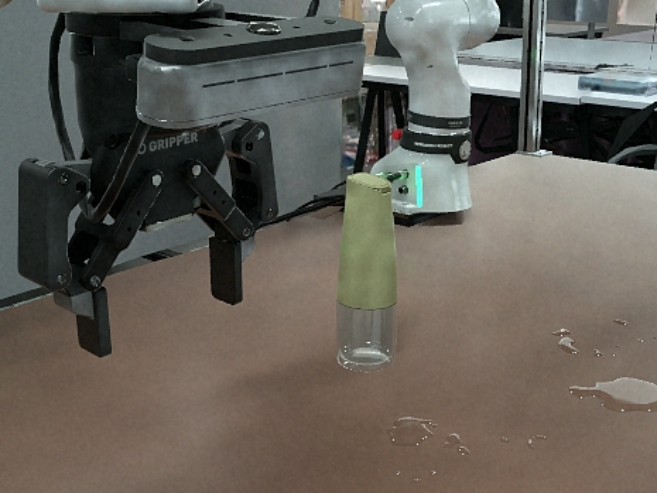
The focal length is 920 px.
Operator: Looking at this photo, what's the depth of the green bottle seen at column 366, row 308?
Robot: About 106.7 centimeters.
Operator: From where this photo was taken, how far away is the surface at column 424, row 444?
Robot: About 93.8 centimeters.
Operator: Roughly how far is the surface at column 199, row 45 from the green bottle seen at column 366, row 308 in the actual scene?
Robot: About 73.1 centimeters.
Operator: what depth is the surface at column 61, row 171 at
Robot: About 41.3 centimeters.
Operator: How far does the camera sit from the surface at column 314, row 40?
Robot: About 39.9 centimeters.
